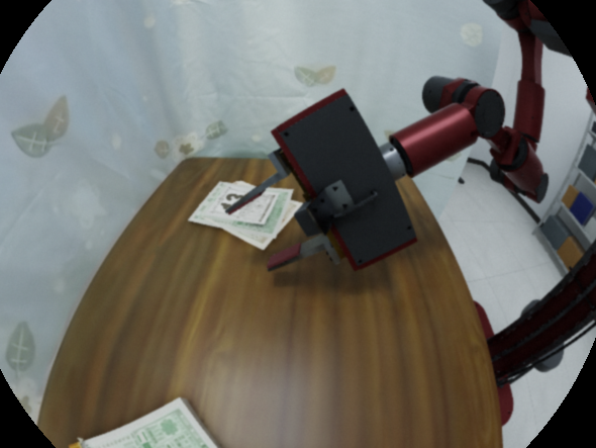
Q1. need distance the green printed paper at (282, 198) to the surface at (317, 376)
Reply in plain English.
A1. That's roughly 298 mm.

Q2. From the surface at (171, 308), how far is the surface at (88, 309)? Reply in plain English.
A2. It comes to 146 mm.

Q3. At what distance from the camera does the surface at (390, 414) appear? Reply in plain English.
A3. I'd say 162 mm.

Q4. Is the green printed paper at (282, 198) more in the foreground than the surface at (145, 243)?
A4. No

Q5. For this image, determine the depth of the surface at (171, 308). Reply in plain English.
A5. Its depth is about 237 mm.

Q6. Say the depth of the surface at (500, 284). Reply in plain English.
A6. That's 1113 mm.

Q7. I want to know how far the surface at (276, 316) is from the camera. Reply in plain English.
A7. Its depth is about 248 mm.

